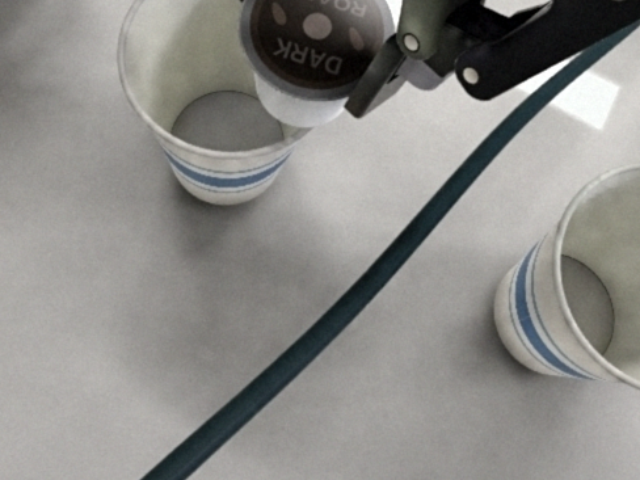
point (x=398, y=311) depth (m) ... 0.41
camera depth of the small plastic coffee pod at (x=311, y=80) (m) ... 0.25
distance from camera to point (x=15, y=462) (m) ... 0.38
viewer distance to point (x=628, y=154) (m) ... 0.45
